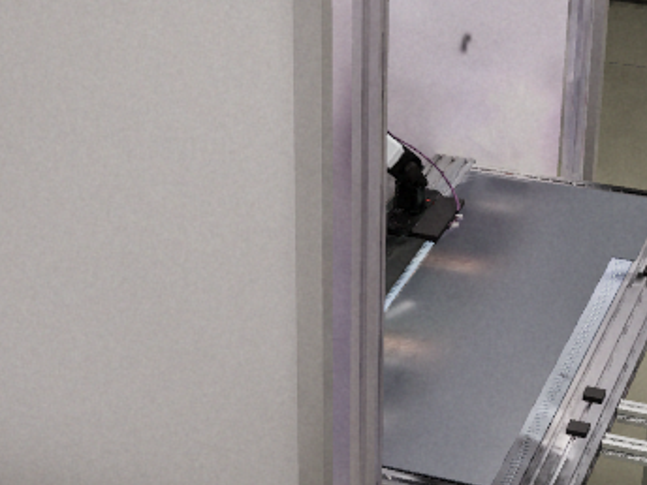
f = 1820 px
The camera sees the point at (585,354) at a depth of 3.23 m.
The point at (395,440) is farther from the camera than the point at (247,29) by 0.62 m.
The point at (612,282) is more remote from the camera than the point at (228,79) by 1.06 m.
Ranking the point at (125,55) and the point at (580,440) by depth, the farther comes out as the point at (580,440).
